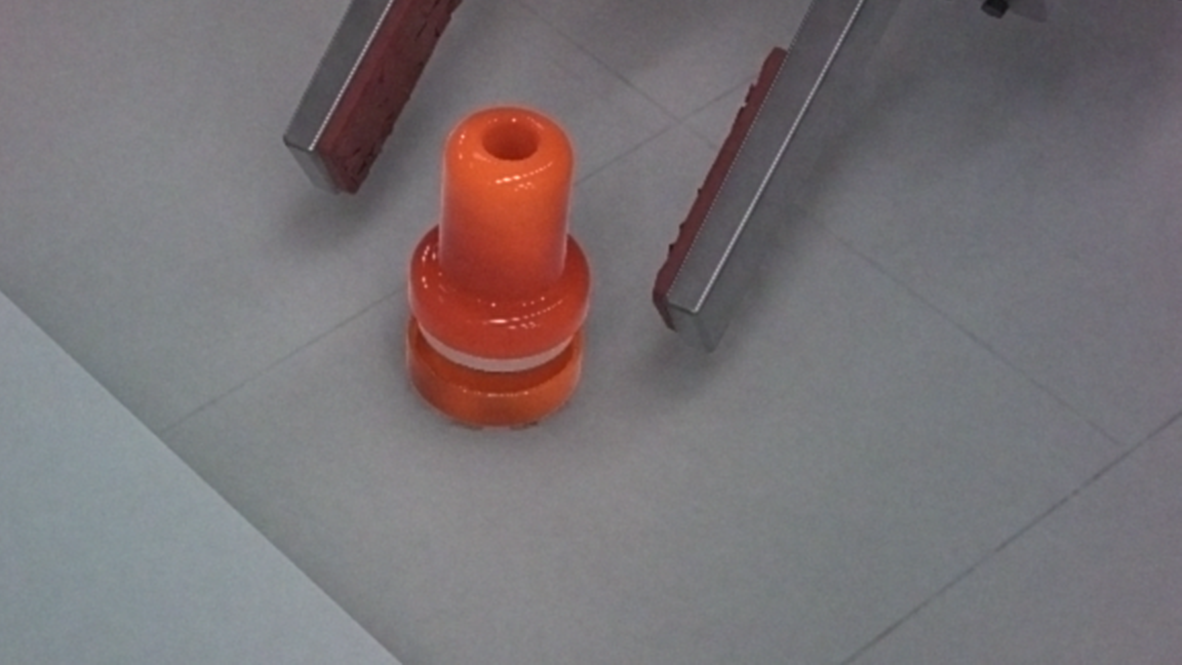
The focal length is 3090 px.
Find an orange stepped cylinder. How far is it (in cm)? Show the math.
Pixel: (516, 296)
Opposite edges: (499, 106), (499, 373)
Size in pixels = 373 − 106 = 267 px
True size ≈ 3.8 cm
Distance = focal length × true size / size in pixels = 3090 × 3.8 / 267 = 44.0 cm
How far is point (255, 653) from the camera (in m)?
0.405
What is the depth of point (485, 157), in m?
0.416
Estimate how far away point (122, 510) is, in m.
0.422
